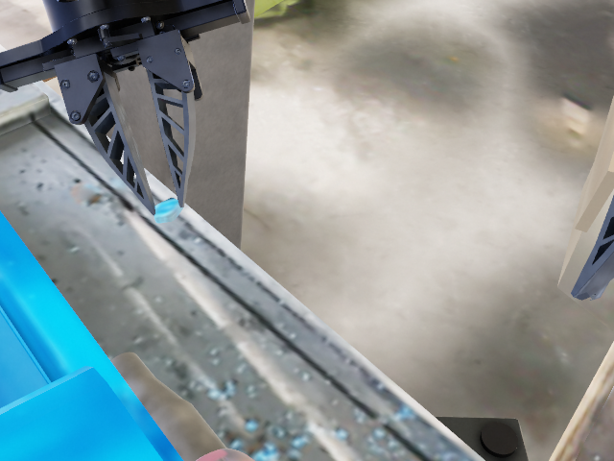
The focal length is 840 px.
Work out how far pixel 218,201 is from the camera's viewpoint. Reply in plain English. About 86.4 centimetres.
Would you say the small blue chip at 164,215 sits under 60 centimetres away from the camera? Answer yes or no. Yes
Please report the distance between the lens and pixel 18,375. Reply in plain English. Around 30.4 centimetres.
Find the distance between pixel 163,2 and the camera. Reply in plain English. Looks like 43.8 centimetres.
Range to pixel 11,443? Reply in plain English. 21.6 centimetres or so.
